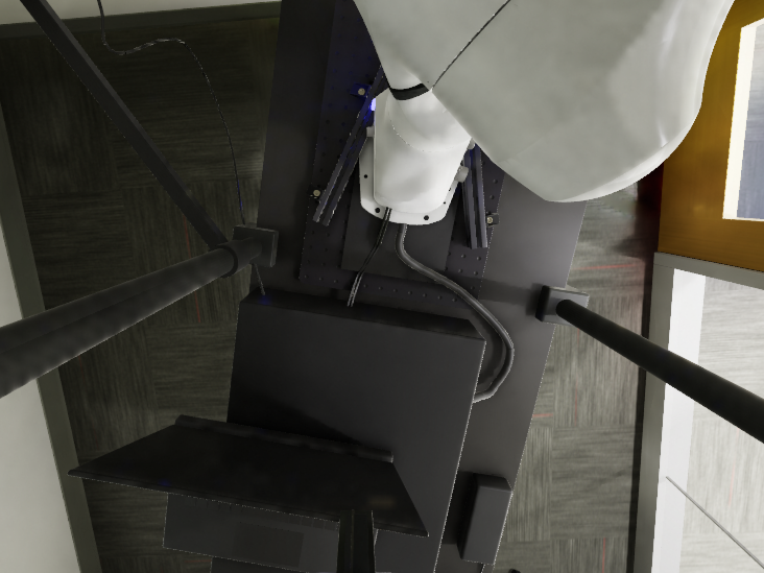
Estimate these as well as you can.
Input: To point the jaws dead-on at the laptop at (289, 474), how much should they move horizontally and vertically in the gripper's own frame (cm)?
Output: 7.8 cm to the left / 12.1 cm down
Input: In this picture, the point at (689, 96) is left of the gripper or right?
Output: right
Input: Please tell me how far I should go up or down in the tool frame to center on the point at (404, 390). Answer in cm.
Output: 6.2 cm down
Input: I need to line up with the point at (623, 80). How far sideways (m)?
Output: 0.128 m to the right
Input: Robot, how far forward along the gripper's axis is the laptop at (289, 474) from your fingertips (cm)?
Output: around 28.0 cm
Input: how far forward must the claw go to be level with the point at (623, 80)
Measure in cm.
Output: around 0.7 cm
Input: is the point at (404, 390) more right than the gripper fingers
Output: yes
